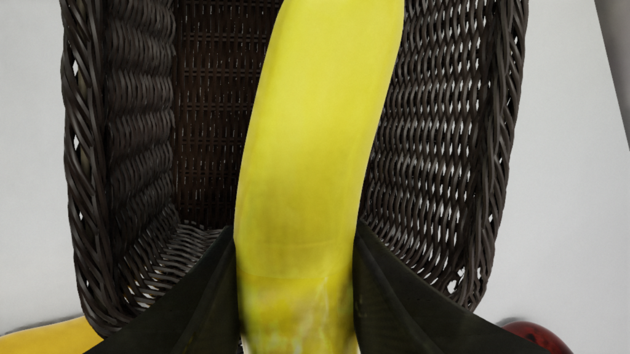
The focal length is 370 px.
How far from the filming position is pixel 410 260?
223 millimetres

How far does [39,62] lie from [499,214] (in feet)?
0.875

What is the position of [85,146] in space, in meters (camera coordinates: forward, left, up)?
(0.140, 0.086, 0.011)

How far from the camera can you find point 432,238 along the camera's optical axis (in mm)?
216

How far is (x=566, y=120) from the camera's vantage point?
0.298m

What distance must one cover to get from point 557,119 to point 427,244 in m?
0.171

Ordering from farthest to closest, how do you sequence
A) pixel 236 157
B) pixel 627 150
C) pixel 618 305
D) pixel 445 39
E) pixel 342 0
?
pixel 618 305, pixel 627 150, pixel 236 157, pixel 445 39, pixel 342 0

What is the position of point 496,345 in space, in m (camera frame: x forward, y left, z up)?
(0.059, -0.029, -0.027)

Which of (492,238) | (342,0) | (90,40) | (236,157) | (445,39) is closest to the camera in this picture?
(342,0)

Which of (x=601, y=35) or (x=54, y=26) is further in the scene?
(x=601, y=35)

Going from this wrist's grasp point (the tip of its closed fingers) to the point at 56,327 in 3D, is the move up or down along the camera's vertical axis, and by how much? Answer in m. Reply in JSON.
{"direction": "down", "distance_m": 0.065}

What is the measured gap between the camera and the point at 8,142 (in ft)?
0.721

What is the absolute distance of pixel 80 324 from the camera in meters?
0.216

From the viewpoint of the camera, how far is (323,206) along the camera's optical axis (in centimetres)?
8.9

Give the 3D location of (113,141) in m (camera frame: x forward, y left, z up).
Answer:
(0.163, 0.088, 0.015)

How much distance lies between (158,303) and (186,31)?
0.190m

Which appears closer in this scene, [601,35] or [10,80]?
[10,80]

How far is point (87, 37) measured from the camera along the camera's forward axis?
5.34 inches

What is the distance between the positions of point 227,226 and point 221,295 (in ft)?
0.099

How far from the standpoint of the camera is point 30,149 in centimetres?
22.2

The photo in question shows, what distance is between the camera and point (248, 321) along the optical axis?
97mm

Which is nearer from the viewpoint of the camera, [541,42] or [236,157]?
[236,157]

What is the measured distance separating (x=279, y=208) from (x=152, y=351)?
0.131ft

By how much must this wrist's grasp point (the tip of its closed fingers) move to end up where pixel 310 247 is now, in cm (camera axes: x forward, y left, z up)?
(-3.0, -0.5, 0.5)

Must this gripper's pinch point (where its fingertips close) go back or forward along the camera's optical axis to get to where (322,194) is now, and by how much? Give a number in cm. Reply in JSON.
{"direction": "back", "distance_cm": 3.2}

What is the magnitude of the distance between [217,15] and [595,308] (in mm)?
391

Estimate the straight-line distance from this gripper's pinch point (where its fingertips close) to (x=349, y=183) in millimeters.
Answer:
39
